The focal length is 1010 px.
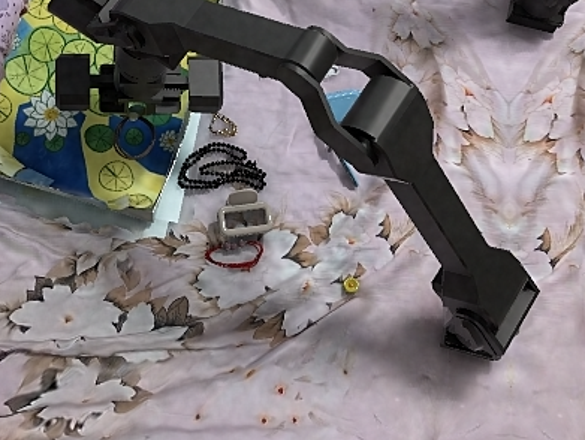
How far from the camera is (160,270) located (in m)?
1.172

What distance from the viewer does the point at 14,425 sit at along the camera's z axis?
1.074m

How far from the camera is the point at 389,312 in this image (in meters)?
1.186

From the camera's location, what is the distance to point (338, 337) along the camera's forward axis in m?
1.162

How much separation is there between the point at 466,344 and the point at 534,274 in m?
0.136

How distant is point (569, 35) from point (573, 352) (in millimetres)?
415

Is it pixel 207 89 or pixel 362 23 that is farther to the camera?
pixel 362 23

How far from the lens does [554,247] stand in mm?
1232

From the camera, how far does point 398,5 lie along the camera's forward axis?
132.9 centimetres

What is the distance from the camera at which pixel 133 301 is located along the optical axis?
116.8 centimetres

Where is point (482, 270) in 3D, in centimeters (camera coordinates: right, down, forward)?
(18.6, 5.0, 102.2)

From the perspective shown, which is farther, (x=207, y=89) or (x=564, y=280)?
(x=564, y=280)

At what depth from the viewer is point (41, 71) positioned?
1.256 metres

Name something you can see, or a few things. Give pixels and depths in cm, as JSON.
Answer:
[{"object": "black bead necklace", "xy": [199, 181], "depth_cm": 122.0}]

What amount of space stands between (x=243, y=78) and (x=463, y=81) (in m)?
0.275

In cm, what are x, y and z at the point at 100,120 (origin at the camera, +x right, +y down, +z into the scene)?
(-23.8, -12.4, 124.2)

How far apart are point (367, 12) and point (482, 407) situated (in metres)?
0.521

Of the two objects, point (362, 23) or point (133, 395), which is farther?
point (362, 23)
